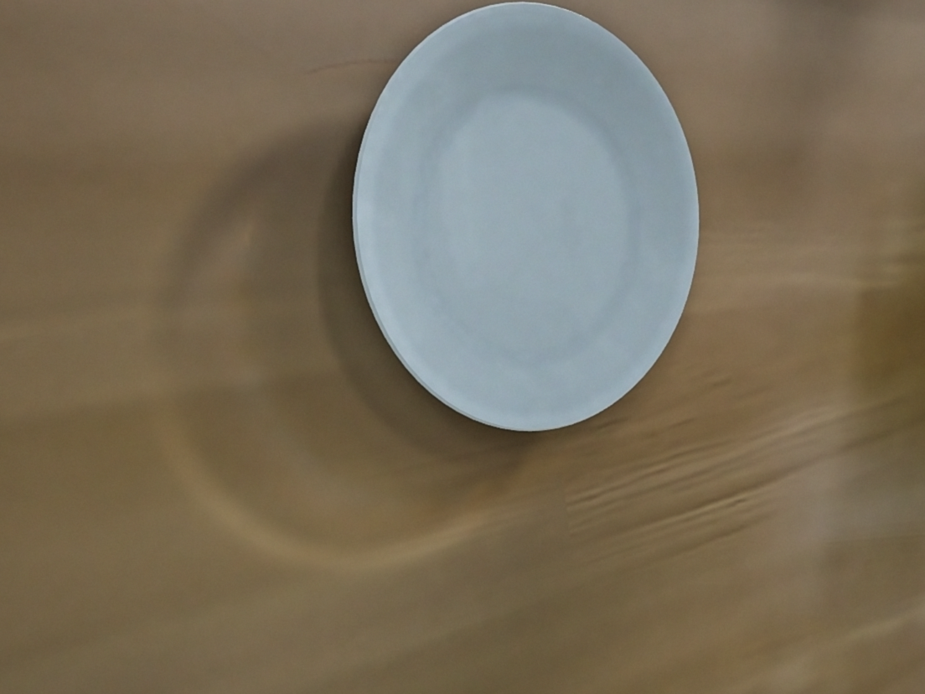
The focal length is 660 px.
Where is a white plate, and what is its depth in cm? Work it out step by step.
Location: (522, 142)
Edges: (525, 2), (525, 430)
Size in pixels = 430 - 2 = 428 px
Actual size ≈ 15.1 cm
Distance from the camera = focal length × actual size / size in pixels = 660 × 15.1 / 428 = 23.3 cm
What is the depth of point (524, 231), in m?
0.26
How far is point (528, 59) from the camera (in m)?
0.24
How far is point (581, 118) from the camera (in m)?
0.26
